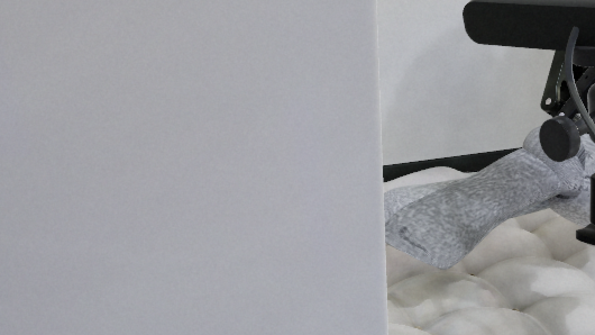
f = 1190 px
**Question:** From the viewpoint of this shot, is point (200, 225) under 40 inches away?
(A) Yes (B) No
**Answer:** A

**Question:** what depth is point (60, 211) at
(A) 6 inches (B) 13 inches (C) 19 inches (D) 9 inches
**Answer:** C

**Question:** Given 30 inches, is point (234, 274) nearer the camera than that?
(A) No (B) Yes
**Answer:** B

